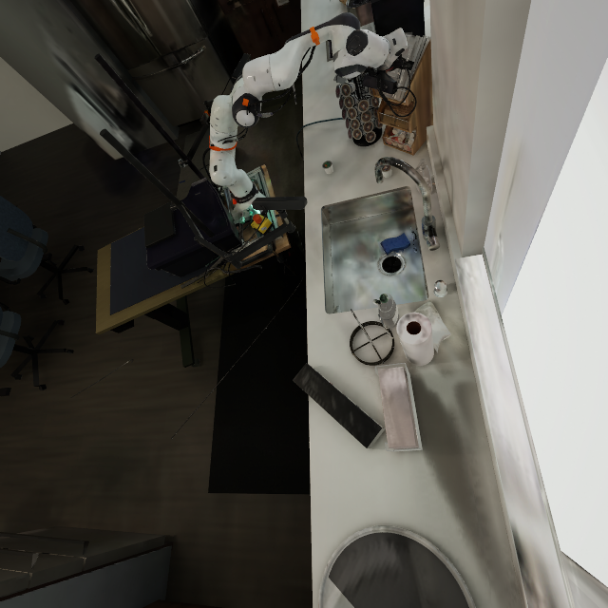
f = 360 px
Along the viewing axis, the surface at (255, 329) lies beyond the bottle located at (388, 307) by 1.38 m.
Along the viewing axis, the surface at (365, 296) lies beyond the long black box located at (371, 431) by 0.44 m.
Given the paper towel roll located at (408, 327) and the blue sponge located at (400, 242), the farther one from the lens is the blue sponge.
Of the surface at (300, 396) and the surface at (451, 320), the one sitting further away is the surface at (300, 396).
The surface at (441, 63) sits 1.06 m from the camera.
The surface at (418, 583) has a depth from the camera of 1.03 m.
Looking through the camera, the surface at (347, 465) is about 1.24 m away.
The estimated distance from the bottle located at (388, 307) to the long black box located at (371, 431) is 0.42 m.
